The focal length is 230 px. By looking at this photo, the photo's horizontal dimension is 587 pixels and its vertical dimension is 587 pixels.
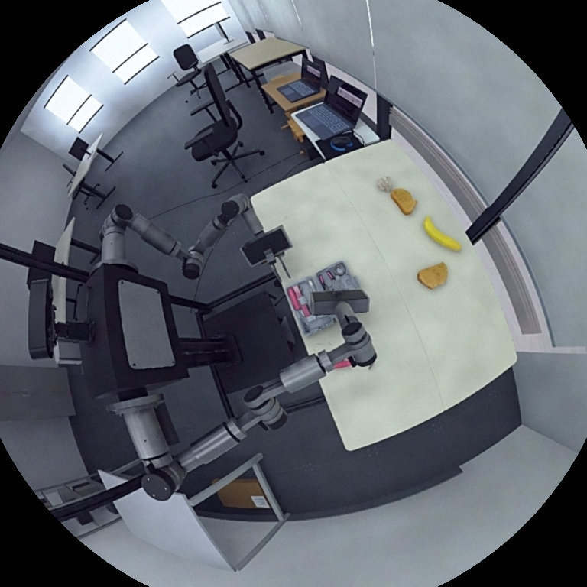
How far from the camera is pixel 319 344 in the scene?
79.7 cm

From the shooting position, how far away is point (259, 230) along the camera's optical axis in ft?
2.303

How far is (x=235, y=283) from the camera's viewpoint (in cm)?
177.1

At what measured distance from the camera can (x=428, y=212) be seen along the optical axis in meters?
0.768

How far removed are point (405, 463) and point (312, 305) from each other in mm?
1531

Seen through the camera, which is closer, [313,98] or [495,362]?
[495,362]

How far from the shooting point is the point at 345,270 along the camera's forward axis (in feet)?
2.653

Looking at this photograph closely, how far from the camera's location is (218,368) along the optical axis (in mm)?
1290

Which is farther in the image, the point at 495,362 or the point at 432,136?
the point at 432,136

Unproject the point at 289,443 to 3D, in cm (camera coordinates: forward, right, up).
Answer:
(142.0, -3.1, -111.7)

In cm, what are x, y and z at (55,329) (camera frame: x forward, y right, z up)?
(26.5, -47.7, -7.1)

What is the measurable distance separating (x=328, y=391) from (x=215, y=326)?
0.879 metres

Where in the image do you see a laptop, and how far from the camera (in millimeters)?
[335,120], 1029 millimeters

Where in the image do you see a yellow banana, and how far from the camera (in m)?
(446, 239), 0.700 m

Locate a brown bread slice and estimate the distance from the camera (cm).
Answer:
(431, 277), 70.8 cm

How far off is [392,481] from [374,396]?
121.7 cm

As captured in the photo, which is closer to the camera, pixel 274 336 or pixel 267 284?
pixel 274 336

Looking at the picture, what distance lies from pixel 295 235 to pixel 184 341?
2.229 feet

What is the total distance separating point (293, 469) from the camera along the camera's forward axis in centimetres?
136.6

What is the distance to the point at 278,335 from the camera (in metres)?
1.246
